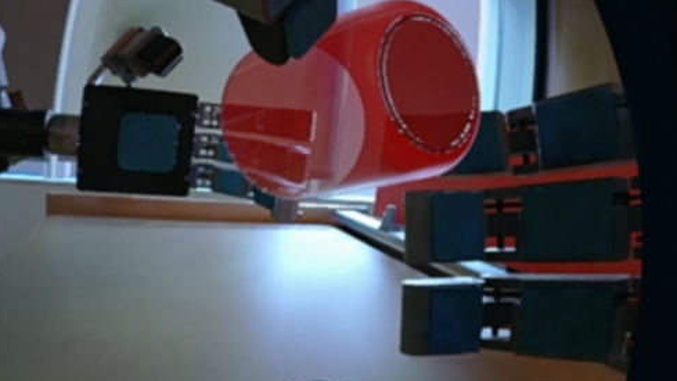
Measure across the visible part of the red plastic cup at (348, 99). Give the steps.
Real size ≈ 5.3 cm
Edges: (330, 27), (370, 188)
Size in the image = √((370 − 330)² + (188 − 27)²) = 166 px
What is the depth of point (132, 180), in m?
0.347
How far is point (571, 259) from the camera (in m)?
0.106
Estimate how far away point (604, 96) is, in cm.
10.3
